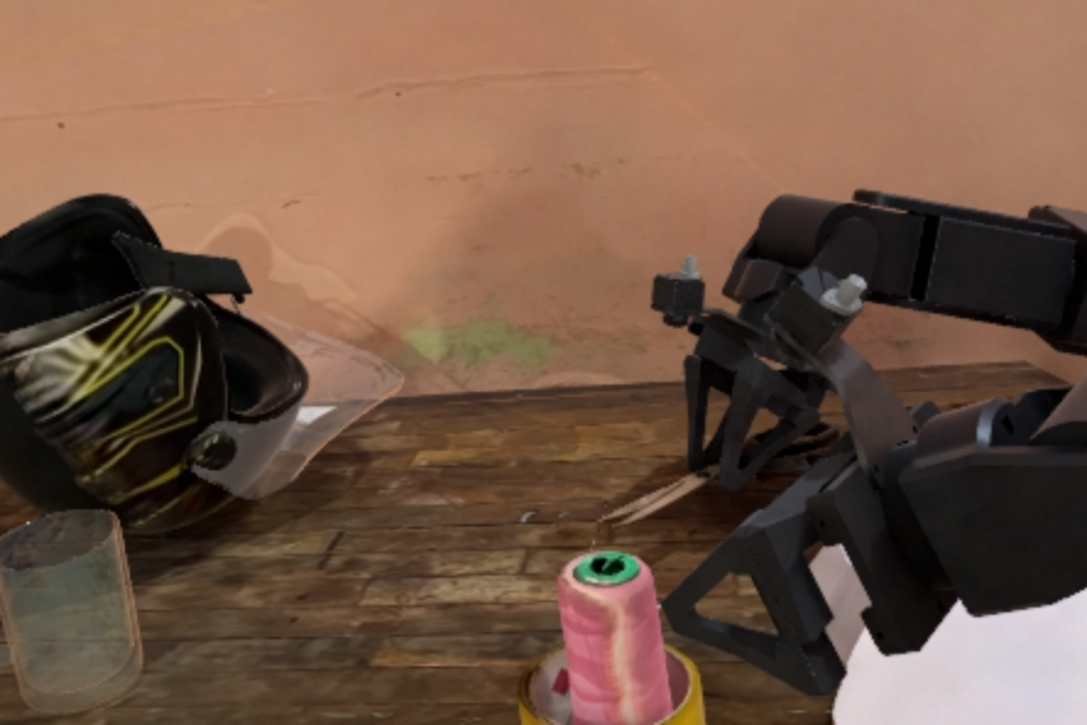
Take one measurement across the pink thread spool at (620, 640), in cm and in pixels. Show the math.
True size ≈ 4.7 cm
Edge pixels: (565, 647), (660, 636)
Size in the image = √((660 − 565)² + (647 − 636)²) = 96 px
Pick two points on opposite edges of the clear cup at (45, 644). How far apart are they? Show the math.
True size ≈ 11.6 cm
Edge pixels: (24, 524), (58, 712)
Size in the image = √((58 − 24)² + (712 − 524)²) = 191 px
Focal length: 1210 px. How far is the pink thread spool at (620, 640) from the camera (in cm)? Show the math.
Distance from the camera = focal length × true size ÷ size in the image = 1210 × 4.7 ÷ 96 = 59.2 cm
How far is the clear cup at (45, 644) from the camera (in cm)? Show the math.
Distance from the camera = focal length × true size ÷ size in the image = 1210 × 11.6 ÷ 191 = 73.5 cm
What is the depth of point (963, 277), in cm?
84.2
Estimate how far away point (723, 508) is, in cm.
88.0
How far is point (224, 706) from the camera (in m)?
0.724
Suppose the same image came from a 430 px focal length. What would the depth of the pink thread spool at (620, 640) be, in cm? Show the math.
Distance from the camera = focal length × true size ÷ size in the image = 430 × 4.7 ÷ 96 = 21.1 cm
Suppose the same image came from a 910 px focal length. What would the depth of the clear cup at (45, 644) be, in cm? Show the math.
Distance from the camera = focal length × true size ÷ size in the image = 910 × 11.6 ÷ 191 = 55.3 cm
